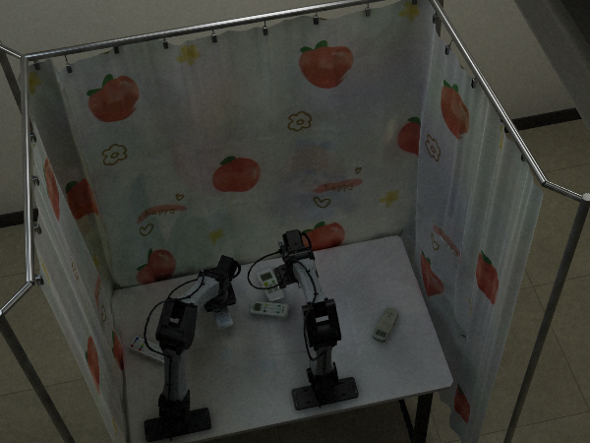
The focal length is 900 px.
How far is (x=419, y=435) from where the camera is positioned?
3.097 m

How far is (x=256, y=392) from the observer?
9.135 feet

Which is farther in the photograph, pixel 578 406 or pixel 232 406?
pixel 578 406

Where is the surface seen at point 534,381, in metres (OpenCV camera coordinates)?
(0.956, 0.638, 3.579)

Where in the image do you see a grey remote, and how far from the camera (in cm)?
(379, 332), 287.7 cm

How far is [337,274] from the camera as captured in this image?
3.045 m

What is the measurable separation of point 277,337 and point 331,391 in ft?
0.966

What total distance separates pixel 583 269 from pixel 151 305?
6.417 feet

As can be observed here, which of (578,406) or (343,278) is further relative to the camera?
(578,406)

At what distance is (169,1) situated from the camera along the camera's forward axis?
134.85 inches

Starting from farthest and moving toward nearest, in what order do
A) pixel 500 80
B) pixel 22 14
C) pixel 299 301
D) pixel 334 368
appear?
1. pixel 500 80
2. pixel 22 14
3. pixel 299 301
4. pixel 334 368

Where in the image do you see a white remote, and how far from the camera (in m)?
(283, 313), 2.932 m

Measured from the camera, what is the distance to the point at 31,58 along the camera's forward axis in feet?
7.438

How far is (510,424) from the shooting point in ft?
8.985

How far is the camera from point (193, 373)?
283.5 cm

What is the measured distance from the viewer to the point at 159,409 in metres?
2.650

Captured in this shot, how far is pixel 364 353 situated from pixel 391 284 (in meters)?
0.285

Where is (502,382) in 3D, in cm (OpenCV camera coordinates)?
(83.1, 64.3, 358.3)

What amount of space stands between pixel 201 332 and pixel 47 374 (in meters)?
1.086
